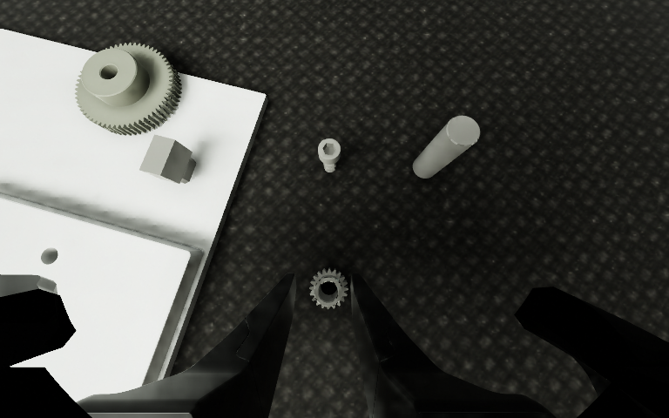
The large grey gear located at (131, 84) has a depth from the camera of 5.6 inches.
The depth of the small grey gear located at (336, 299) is 4.9 inches.
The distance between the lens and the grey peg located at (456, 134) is 4.3 inches.
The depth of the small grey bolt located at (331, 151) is 5.3 inches.
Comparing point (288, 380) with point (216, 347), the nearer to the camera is point (216, 347).
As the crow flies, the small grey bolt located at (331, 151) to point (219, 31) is 5.6 inches.
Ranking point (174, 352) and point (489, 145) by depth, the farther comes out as point (489, 145).
